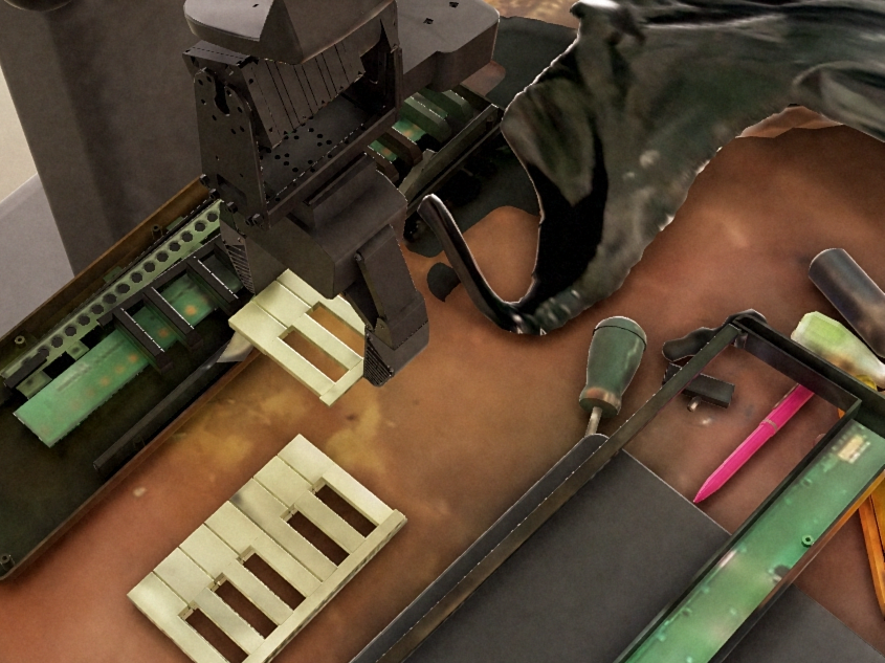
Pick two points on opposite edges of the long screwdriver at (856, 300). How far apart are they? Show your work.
Real span ≈ 2.7 cm
Edges: (842, 314), (875, 284)
Span in pixels = sqrt((875 - 842)^2 + (314 - 284)^2) = 45 px
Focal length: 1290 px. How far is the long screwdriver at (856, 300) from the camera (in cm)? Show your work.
Distance from the camera = focal length * real span / span in pixels = 1290 * 2.7 / 45 = 77.4 cm
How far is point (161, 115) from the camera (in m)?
1.070
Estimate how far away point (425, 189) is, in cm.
89.9
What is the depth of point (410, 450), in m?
0.788
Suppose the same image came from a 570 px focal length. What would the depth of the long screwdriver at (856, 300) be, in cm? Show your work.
Distance from the camera = focal length * real span / span in pixels = 570 * 2.7 / 45 = 34.2 cm
